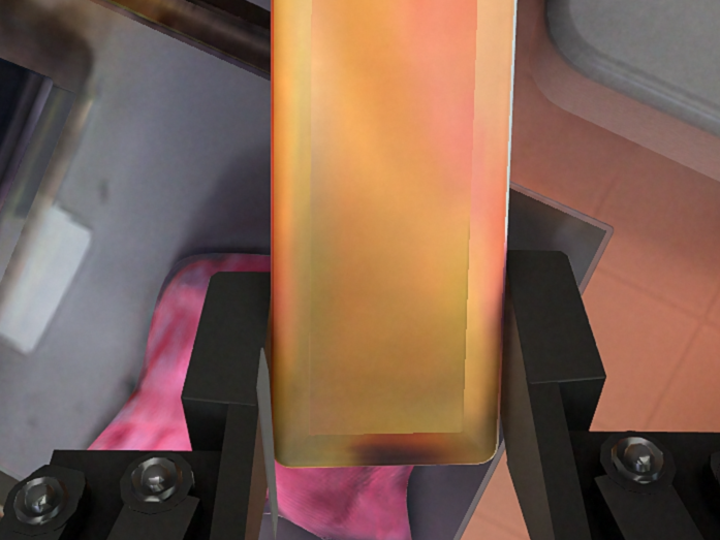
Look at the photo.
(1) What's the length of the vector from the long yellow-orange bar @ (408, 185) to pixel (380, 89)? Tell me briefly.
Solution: About 11 mm.
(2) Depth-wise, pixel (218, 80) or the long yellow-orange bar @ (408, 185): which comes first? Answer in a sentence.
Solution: The long yellow-orange bar @ (408, 185) is the nearer one.
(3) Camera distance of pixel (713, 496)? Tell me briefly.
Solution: 77 mm.
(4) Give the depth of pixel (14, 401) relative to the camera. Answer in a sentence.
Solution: I'd estimate 364 mm.
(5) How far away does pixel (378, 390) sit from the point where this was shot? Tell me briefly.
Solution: Looks like 95 mm.
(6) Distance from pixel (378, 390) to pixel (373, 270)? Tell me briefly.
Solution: Around 14 mm.
